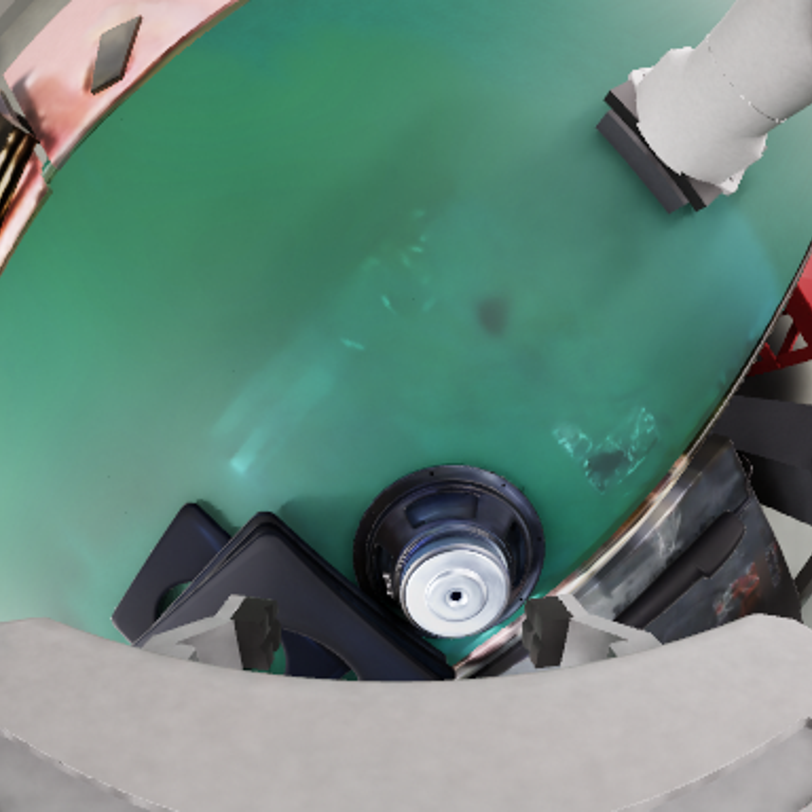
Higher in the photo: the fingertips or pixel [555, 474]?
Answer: Pixel [555, 474].
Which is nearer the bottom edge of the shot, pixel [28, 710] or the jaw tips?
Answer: Pixel [28, 710].
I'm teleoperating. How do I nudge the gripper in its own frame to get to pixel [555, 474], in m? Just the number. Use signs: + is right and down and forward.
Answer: 0.168, 0.019, 0.292
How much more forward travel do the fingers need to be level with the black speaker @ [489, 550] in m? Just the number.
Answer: 0.214
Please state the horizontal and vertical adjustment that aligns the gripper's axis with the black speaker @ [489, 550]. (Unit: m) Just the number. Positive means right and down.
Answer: 0.079, 0.068
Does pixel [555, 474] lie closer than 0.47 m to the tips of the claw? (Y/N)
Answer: Y.
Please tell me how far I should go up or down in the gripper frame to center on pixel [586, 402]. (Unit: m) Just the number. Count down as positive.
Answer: -0.057
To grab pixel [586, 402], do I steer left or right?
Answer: right
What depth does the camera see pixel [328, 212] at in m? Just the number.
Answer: 0.410
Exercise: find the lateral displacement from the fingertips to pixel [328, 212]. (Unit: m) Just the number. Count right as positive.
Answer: -0.075
